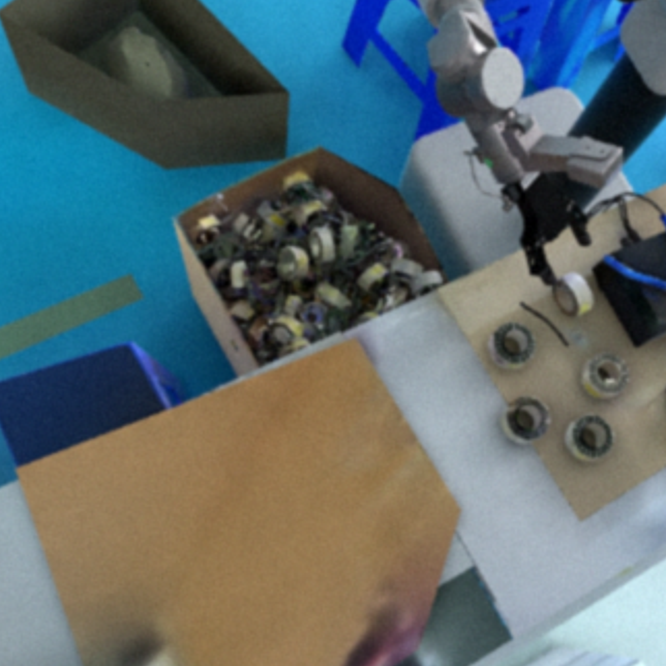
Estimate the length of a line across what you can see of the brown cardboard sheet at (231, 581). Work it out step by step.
Actual span ~ 54.4 cm
Edge pixels: (74, 642), (452, 496)
Span in the image = sqrt((452 - 74)**2 + (642 - 496)**2) = 405 px
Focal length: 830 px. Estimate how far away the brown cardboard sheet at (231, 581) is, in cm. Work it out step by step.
Depth = focal length * actual span / span in the image = 830 * 54.4 / 405 = 111.5 cm
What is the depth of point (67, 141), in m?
2.043
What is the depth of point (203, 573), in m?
1.128
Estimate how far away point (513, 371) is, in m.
1.292
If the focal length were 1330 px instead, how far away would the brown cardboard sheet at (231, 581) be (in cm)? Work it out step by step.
Depth = focal length * actual span / span in the image = 1330 * 54.4 / 405 = 178.6 cm
